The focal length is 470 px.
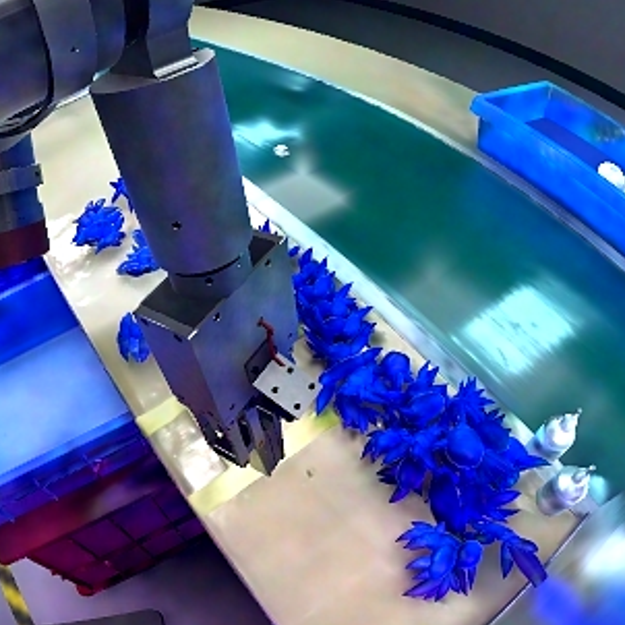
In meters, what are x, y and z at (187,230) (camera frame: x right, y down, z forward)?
(-0.050, -0.034, 0.187)

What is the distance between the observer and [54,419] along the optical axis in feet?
2.850

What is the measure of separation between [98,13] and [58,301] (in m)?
1.004

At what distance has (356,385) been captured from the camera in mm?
475

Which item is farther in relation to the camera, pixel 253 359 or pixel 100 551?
pixel 100 551

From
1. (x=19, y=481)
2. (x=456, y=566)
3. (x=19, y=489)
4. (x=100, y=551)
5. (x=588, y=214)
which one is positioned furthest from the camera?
(x=100, y=551)

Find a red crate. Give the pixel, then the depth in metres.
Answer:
(102,539), 0.868 metres

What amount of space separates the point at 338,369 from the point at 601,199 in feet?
1.862

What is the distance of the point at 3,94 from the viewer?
4.07 inches

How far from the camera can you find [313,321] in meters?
0.538

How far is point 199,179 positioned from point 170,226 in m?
0.025

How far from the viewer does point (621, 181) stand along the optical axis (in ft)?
2.435

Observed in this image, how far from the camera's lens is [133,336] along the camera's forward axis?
1.739 ft

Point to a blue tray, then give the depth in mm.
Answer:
(568,139), 894 mm

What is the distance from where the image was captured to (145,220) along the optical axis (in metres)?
0.187

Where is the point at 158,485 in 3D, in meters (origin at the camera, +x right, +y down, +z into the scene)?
(-0.281, 0.319, 0.798)

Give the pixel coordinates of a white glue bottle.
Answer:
(545, 443)

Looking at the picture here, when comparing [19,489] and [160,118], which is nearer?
[160,118]

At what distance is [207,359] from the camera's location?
0.734 feet

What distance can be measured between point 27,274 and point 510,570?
131.4 cm
